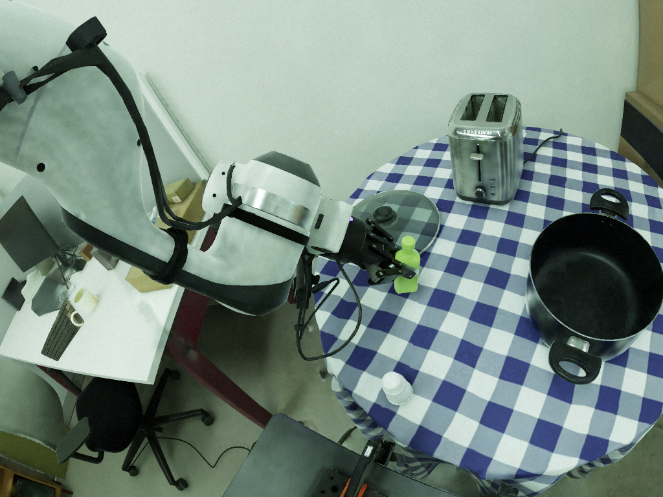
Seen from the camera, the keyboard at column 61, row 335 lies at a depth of 40.0 inches.
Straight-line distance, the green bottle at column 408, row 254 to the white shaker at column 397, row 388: 8.3 inches.
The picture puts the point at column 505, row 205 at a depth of 26.1 inches.
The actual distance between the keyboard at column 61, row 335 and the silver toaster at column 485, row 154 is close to 63.6 inches.
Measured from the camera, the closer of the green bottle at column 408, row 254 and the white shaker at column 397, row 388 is the white shaker.
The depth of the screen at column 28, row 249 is 48.9 inches.
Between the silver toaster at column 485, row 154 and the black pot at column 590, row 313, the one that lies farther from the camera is the silver toaster.
